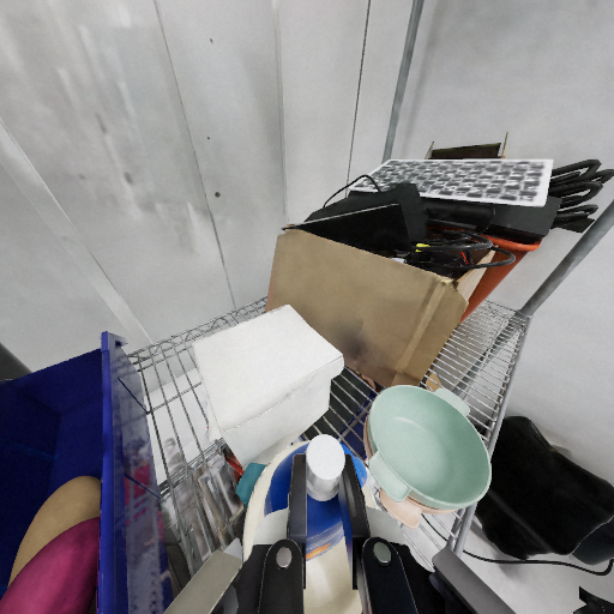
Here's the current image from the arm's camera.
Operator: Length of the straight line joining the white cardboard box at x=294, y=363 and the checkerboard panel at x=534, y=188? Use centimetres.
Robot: 42.8 centimetres
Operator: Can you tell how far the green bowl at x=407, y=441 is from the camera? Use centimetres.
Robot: 25.6 centimetres
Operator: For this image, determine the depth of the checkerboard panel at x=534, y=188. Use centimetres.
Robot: 28.6 centimetres
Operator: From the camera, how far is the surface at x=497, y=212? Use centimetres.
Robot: 36.1 centimetres
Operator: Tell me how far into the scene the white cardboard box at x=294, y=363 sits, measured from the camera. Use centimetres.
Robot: 22.1 centimetres
